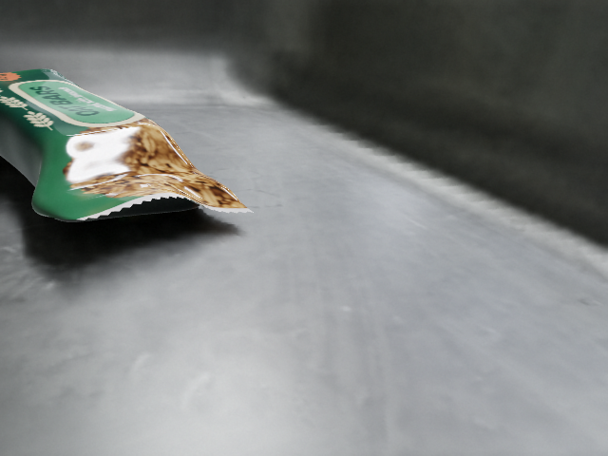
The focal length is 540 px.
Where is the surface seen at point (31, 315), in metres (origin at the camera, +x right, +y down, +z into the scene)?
(-0.053, 0.017, 0.106)

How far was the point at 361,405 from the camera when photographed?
0.09 meters

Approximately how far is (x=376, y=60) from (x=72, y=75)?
0.14 metres

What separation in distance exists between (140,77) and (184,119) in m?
0.04

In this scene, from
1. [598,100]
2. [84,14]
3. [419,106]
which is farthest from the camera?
[84,14]

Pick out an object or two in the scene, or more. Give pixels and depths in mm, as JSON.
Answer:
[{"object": "green snack bar", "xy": [59, 123], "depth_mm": 147}]

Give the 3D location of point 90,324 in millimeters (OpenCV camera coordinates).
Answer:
(-41, 19, 105)

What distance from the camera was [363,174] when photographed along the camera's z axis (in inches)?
8.01

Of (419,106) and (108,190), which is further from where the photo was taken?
(419,106)

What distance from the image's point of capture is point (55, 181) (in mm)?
130

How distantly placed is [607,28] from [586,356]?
0.350 feet

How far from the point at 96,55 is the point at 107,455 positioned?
0.773 feet

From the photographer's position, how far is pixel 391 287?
12.8 cm

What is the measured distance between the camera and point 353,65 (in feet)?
0.87

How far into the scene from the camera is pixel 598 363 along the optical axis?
0.355 feet

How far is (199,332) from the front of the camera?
0.10 metres

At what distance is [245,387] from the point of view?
9.3 centimetres

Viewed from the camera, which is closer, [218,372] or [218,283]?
[218,372]
